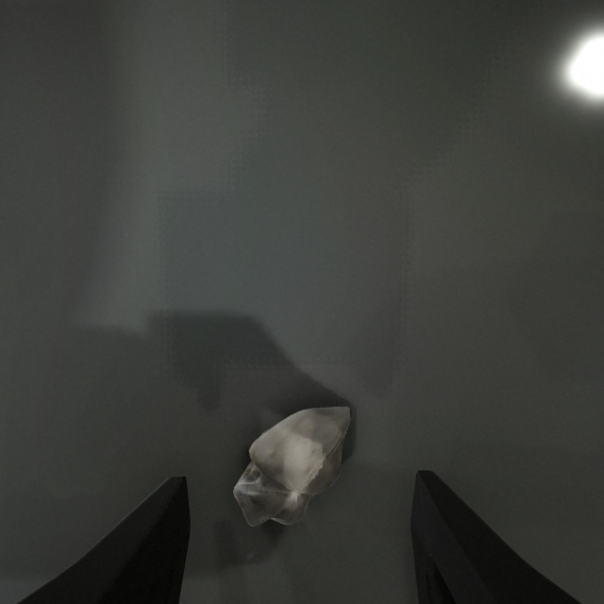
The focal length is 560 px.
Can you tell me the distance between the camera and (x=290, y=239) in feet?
0.363

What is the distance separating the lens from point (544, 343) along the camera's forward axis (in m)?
0.121

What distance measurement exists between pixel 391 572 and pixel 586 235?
97mm

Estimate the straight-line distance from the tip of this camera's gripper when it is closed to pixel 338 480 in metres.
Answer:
0.027

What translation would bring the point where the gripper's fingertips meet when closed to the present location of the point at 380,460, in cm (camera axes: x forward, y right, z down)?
(2.3, 1.9, -0.1)

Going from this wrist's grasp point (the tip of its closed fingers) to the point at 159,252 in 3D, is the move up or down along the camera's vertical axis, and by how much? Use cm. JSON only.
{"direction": "up", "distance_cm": 4.8}

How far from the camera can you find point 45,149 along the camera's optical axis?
0.338 ft

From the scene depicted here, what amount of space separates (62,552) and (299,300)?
9.2cm

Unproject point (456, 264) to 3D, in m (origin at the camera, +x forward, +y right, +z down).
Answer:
(0.114, 0.031, -0.008)

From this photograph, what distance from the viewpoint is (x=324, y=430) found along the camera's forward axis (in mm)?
122

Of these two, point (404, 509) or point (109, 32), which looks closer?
point (109, 32)

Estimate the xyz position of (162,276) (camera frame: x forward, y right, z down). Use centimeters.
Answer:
(11.3, -2.8, -0.5)

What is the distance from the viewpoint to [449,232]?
4.36 inches

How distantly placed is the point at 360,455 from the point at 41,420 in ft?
0.241

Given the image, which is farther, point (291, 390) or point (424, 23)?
point (291, 390)

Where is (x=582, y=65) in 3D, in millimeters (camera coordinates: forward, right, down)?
(99, 50, -42)

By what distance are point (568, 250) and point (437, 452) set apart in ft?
0.178

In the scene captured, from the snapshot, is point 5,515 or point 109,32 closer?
point 109,32

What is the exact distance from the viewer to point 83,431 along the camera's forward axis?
5.03 inches

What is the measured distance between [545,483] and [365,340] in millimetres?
60

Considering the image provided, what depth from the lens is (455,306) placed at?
0.385ft

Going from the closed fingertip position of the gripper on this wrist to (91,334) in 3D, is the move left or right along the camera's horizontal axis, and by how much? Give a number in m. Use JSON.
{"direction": "left", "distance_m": 0.044}

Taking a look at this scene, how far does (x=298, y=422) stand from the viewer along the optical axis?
12.1cm

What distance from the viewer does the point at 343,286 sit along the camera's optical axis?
115 mm

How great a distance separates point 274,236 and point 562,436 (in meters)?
0.082
